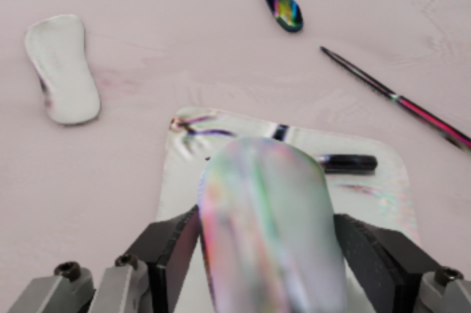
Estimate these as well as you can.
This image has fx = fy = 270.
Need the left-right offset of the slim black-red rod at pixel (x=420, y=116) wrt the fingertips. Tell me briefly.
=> Roughly 15.7 cm right.
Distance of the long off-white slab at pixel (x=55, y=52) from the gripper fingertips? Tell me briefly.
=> The long off-white slab at pixel (x=55, y=52) is 28.3 cm away.
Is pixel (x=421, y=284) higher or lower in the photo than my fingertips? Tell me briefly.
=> In the photo, pixel (x=421, y=284) appears lower than the fingertips.
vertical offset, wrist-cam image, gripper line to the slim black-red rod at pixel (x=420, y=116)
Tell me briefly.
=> Estimate: 4.3 cm up.
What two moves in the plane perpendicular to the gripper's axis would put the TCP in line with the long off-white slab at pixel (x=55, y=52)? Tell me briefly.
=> You'd move 20.7 cm left and 10.5 cm up.
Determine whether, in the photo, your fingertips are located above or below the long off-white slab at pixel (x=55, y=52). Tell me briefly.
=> In the photo, the fingertips are below the long off-white slab at pixel (x=55, y=52).
